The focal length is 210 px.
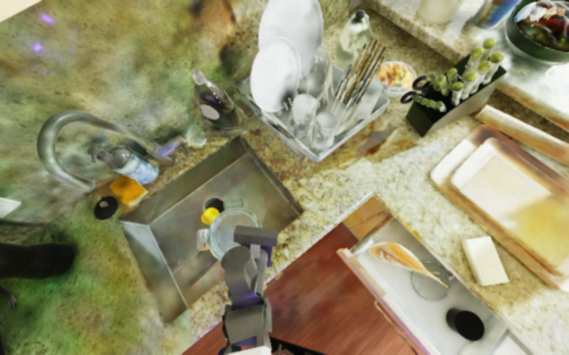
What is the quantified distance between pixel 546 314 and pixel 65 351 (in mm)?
1288

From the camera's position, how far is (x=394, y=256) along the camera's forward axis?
597mm

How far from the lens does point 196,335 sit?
0.58 meters

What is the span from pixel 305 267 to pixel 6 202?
1375 millimetres

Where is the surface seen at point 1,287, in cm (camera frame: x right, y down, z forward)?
(-90.4, 35.1, 67.1)

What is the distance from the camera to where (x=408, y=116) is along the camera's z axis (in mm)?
717

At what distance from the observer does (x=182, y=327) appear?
1.933 ft

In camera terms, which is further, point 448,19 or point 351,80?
point 448,19

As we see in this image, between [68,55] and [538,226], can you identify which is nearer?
[68,55]

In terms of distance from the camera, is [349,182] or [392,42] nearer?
[349,182]

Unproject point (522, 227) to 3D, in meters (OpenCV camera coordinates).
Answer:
(0.643, 0.136, 0.568)

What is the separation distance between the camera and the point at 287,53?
669 millimetres

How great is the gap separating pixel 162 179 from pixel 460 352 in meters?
1.09

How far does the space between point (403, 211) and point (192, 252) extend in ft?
2.47

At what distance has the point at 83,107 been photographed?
0.55 m

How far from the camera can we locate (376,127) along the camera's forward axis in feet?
2.44

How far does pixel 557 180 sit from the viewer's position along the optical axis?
0.62 m
